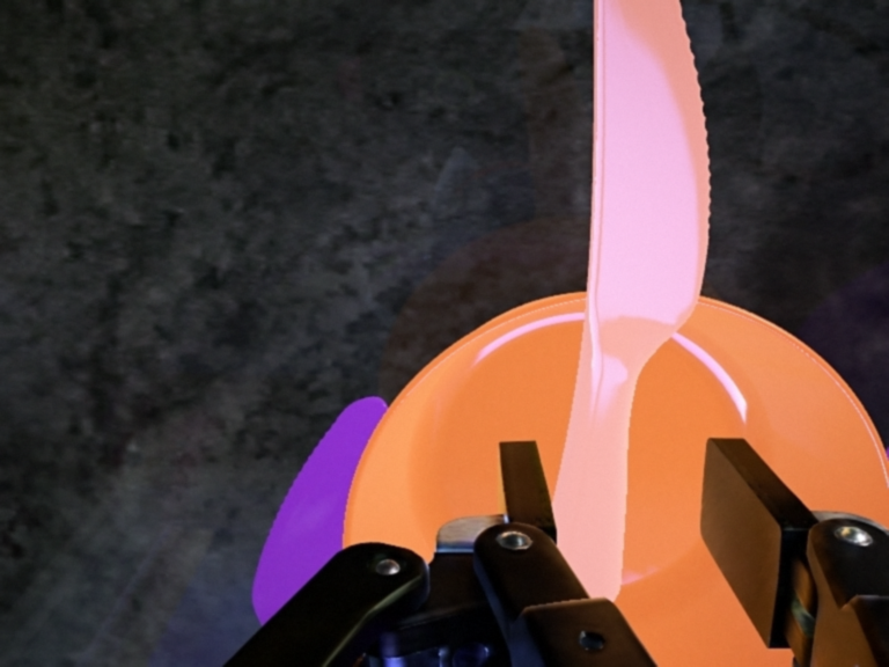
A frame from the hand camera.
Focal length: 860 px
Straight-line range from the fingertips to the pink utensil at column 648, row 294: 4 centimeters.
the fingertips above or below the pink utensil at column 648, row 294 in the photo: Below.
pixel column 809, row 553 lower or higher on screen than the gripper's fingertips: Lower.
